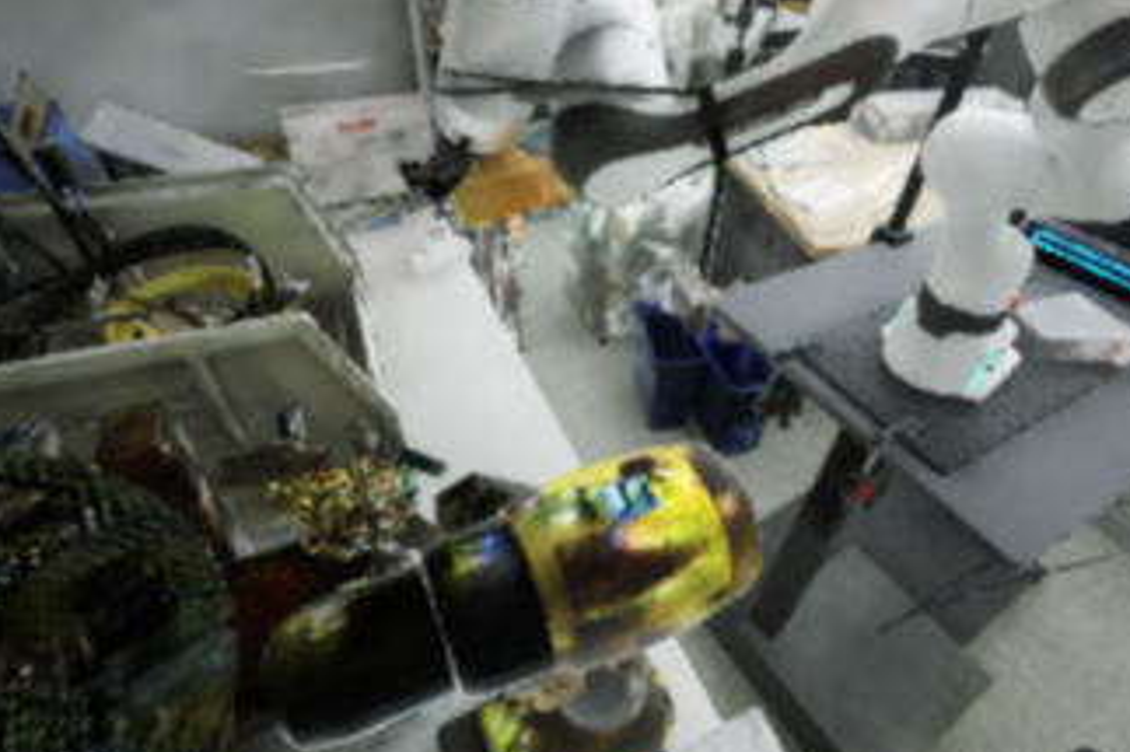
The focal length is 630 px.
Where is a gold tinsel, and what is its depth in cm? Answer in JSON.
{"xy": [257, 484], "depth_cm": 32.5}
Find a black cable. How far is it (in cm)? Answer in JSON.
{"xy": [61, 292], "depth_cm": 42.4}
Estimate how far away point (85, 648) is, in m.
0.175
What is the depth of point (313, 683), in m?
0.174
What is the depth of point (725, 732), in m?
0.285
